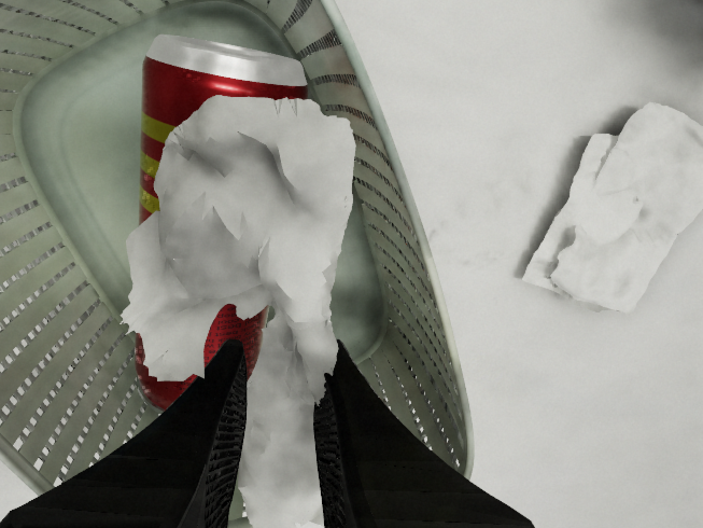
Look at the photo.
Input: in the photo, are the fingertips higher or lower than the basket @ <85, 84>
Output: The fingertips are lower in the photo.
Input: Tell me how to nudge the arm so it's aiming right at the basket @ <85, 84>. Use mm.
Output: Just 84 millimeters left and 66 millimeters up.
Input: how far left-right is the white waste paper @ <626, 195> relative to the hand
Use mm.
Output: From here, 146 millimeters right.
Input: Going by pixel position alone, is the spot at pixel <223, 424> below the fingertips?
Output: Yes.
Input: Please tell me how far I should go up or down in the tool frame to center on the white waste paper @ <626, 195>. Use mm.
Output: That's 21 millimeters up, gripper frame.
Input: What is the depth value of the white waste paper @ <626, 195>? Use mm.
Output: About 202 millimeters.
